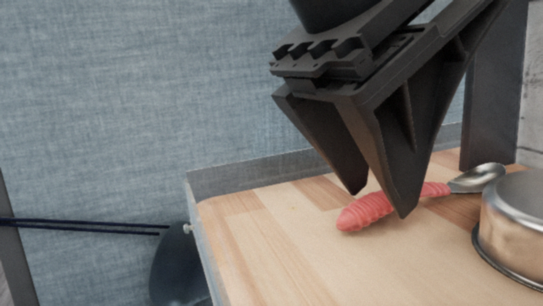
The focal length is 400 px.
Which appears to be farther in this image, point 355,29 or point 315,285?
point 315,285

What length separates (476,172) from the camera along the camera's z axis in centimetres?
29.1

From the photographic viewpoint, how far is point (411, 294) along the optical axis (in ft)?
0.581

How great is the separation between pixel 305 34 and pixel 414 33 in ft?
0.177

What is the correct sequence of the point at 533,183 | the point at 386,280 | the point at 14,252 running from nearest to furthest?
the point at 386,280 < the point at 533,183 < the point at 14,252

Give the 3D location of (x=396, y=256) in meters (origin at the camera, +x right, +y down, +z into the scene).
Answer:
(0.064, 0.053, 0.207)

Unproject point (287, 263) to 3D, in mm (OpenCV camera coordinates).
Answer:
(8, 58, 210)

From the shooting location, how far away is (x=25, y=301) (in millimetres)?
328

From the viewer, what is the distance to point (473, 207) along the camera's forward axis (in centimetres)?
25.2

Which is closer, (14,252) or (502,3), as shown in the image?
(502,3)

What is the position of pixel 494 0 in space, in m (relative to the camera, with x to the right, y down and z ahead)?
(0.104, -0.071, 0.188)

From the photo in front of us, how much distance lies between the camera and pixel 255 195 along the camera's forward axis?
0.303m

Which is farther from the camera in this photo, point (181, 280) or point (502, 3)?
point (181, 280)

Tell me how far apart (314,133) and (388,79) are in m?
0.076

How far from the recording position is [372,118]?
164 mm

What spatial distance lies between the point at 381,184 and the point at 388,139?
2.3 centimetres

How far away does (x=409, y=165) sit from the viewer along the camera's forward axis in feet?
0.664

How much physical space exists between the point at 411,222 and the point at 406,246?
30 millimetres

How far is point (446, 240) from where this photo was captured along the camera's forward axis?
21.7 centimetres

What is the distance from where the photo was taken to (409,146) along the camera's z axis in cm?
19.9

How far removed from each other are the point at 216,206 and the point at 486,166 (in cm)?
19.7

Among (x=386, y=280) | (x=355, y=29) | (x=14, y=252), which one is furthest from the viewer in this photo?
(x=14, y=252)

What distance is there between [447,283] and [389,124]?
7.7 centimetres
